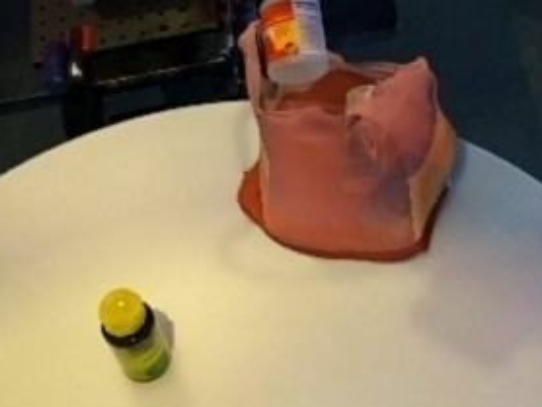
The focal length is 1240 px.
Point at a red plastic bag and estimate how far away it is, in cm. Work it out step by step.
Pixel: (312, 176)
Endpoints: (259, 131), (450, 175)
Apparent size = √((450 − 259)² + (175 − 131)²) = 196 px
Real size ≈ 19.4 cm
Distance = focal length × real size ÷ apparent size = 1240 × 19.4 ÷ 196 = 122.7 cm
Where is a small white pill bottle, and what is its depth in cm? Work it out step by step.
Pixel: (301, 16)
Endpoints: (263, 38), (323, 30)
Apparent size = √((323 − 263)² + (38 − 30)²) = 61 px
Real size ≈ 5.5 cm
Distance = focal length × real size ÷ apparent size = 1240 × 5.5 ÷ 61 = 111.8 cm
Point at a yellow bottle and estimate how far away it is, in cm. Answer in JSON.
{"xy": [143, 351], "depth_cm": 113.1}
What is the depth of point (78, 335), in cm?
122.0
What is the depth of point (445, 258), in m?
1.22
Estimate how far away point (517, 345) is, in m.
1.15
